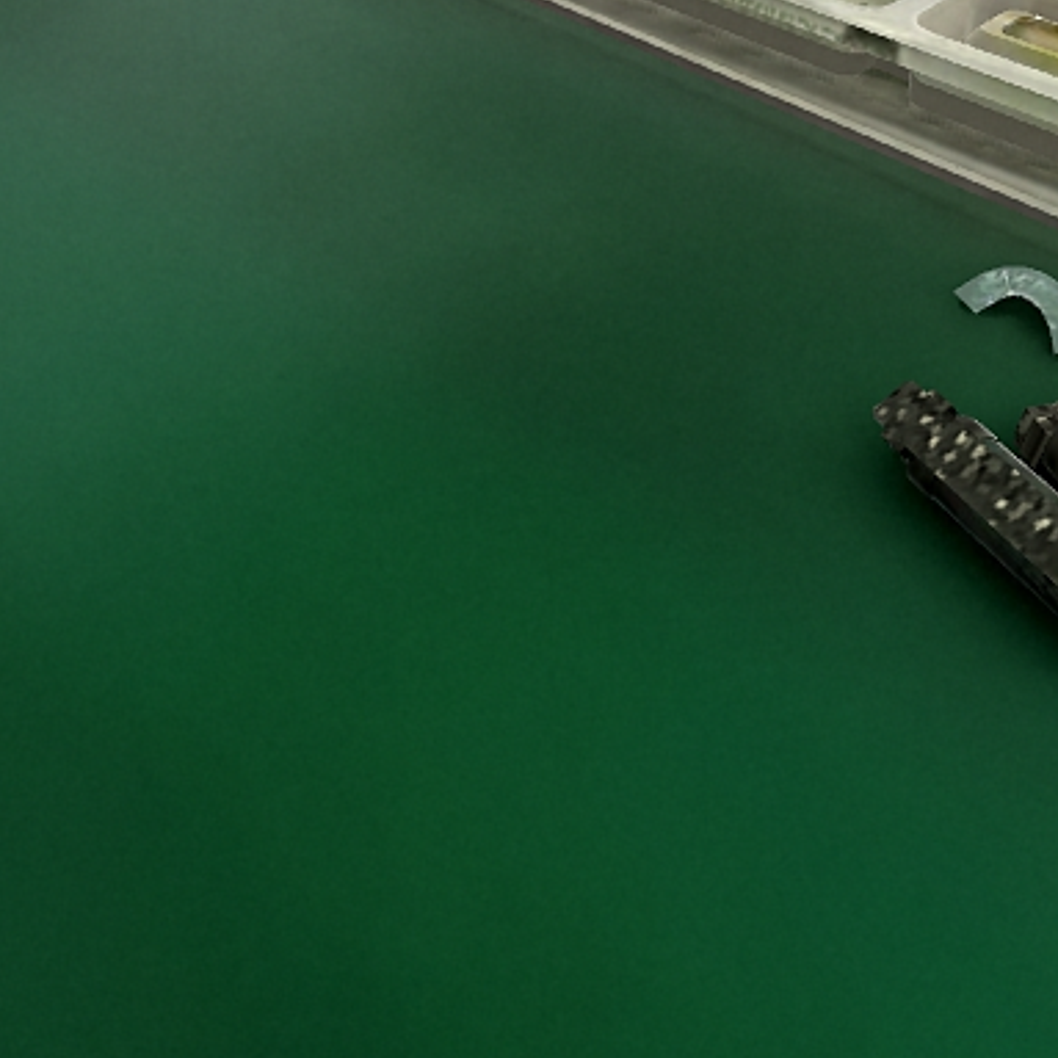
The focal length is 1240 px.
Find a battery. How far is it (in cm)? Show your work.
Pixel: (995, 498)
Endpoints: (992, 554), (1052, 488)
Span in pixels = √((1052 - 992)² + (554 - 488)²) = 89 px
Actual span ≈ 1.6 cm
Distance from the camera = focal length × actual span / span in pixels = 1240 × 1.6 / 89 = 22.3 cm
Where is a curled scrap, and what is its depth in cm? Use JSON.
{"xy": [1053, 308], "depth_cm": 29.4}
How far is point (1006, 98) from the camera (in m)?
0.329
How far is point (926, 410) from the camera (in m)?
0.251
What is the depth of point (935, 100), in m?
0.360
